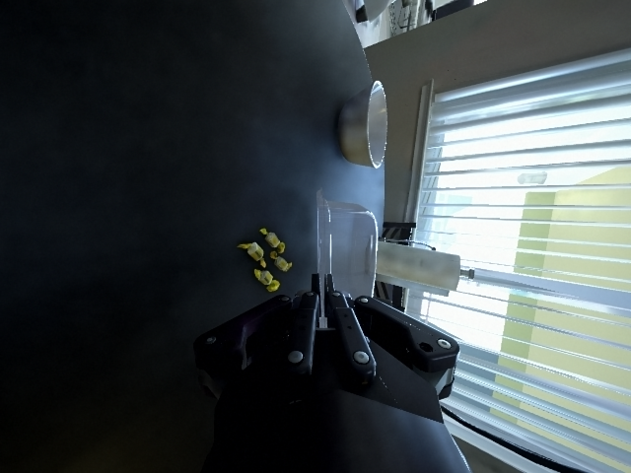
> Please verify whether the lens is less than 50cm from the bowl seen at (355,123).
Yes
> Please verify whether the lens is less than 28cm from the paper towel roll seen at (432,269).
No
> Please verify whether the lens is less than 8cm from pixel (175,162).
No
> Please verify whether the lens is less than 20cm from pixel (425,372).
Yes
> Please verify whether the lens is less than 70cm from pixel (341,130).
Yes
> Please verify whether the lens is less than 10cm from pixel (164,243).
No
